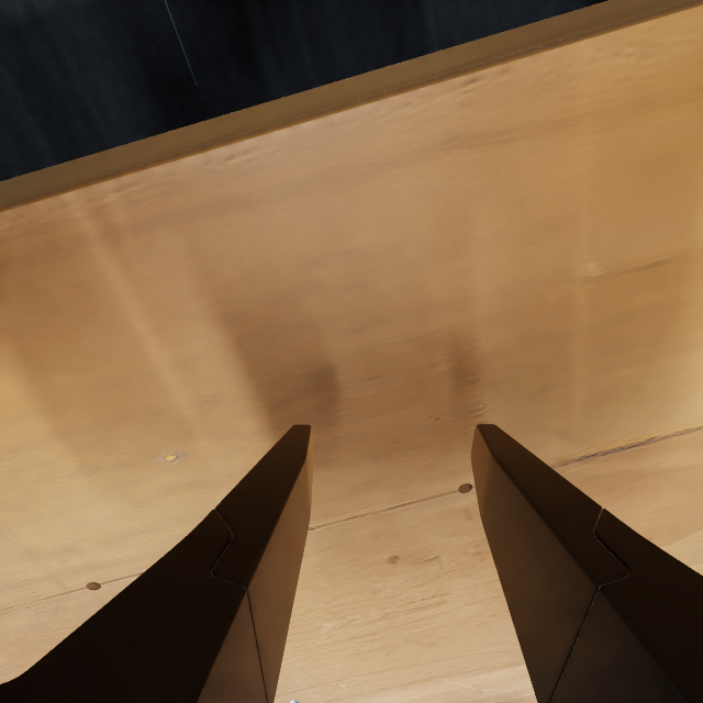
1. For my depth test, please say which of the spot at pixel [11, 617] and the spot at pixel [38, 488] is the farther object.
Of the spot at pixel [11, 617] and the spot at pixel [38, 488], the more distant from the viewpoint is the spot at pixel [11, 617].
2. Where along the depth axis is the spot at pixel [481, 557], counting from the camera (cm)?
The estimated depth of the spot at pixel [481, 557] from the camera is 25.0 cm.
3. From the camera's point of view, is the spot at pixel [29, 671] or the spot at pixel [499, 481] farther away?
Of the spot at pixel [499, 481] and the spot at pixel [29, 671], the one sitting further away is the spot at pixel [499, 481].
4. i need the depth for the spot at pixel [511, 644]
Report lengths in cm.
Measured from the camera, the spot at pixel [511, 644] is 29.8 cm away.
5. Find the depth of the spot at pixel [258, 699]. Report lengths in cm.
The spot at pixel [258, 699] appears at a camera distance of 8.7 cm.
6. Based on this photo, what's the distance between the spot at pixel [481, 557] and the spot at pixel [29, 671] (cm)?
In the real scene, the spot at pixel [481, 557] and the spot at pixel [29, 671] are separated by 21.4 cm, point to point.
